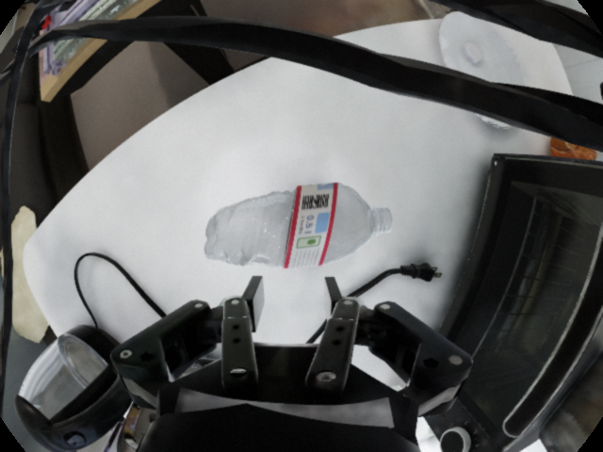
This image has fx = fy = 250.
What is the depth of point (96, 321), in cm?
27.8
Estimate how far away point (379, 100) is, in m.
0.237
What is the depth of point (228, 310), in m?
0.107
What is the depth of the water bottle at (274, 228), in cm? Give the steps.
Real span ≈ 16.8 cm
Edge pixels: (206, 235), (391, 217)
Span in pixels = √((391 - 206)² + (235 - 217)²) = 186 px
Depth = focal length × real span / span in pixels = 250 × 16.8 / 186 = 22.6 cm
